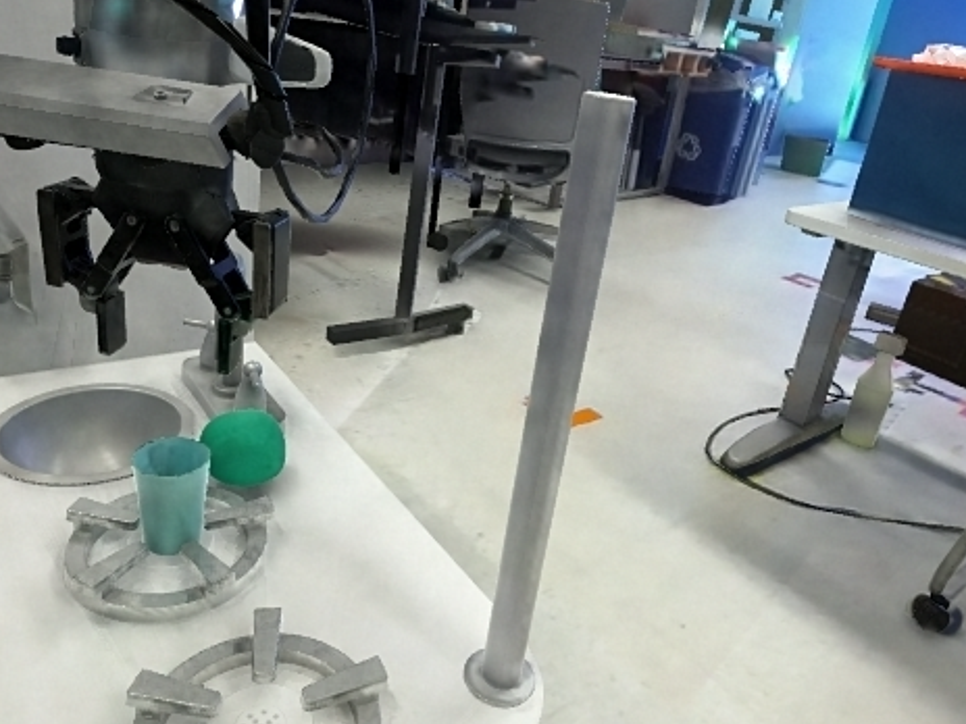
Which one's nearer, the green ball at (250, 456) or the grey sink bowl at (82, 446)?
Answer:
green ball
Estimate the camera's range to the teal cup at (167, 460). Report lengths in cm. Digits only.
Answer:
53.1
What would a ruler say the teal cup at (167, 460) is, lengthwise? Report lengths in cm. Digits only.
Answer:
7.9
